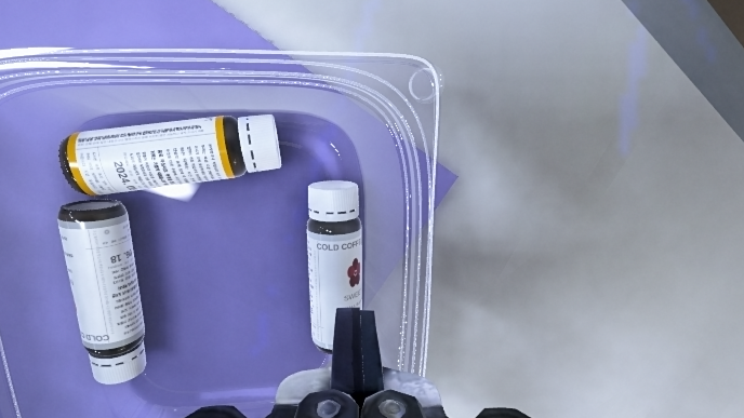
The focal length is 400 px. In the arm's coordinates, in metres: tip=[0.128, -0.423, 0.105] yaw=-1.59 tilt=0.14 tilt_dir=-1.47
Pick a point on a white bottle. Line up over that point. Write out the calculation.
White bottle: at (345, 285)
Where the gripper would land: (334, 270)
Gap right in the picture ~ 0.005 m
Gap up in the picture ~ -0.007 m
Picture right, in the arm's axes = (cos(yaw), sin(yaw)) = (cos(-1.59), sin(-1.59)) = (-0.019, -1.000)
Picture up, in the arm's axes = (-sin(yaw), cos(yaw)) = (1.000, -0.019)
Move = gap right * picture right + gap up * picture up = 0.005 * (-0.019, -1.000) + (-0.007) * (1.000, -0.019) = (-0.007, -0.005) m
New position = tip + move = (0.128, -0.423) + (-0.007, -0.005) = (0.121, -0.428) m
Distance to move = sqrt((-0.007)**2 + (-0.005)**2) = 0.009 m
Already lined up (within 0.02 m)? 0.009 < 0.02, so yes
